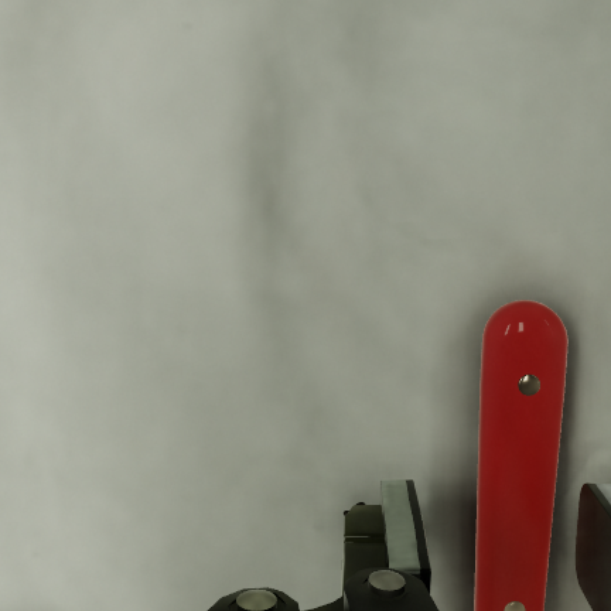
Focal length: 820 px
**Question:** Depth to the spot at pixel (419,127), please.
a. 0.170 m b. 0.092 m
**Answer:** a

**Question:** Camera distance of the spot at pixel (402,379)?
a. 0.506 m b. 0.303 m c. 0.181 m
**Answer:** c

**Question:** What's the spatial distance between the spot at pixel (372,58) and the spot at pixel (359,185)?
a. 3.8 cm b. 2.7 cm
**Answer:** b

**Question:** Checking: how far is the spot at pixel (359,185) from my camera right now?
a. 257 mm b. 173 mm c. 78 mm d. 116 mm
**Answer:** b

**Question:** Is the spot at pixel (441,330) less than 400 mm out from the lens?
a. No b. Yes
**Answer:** b

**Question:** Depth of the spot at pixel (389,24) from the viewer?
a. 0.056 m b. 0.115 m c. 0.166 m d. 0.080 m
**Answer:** c

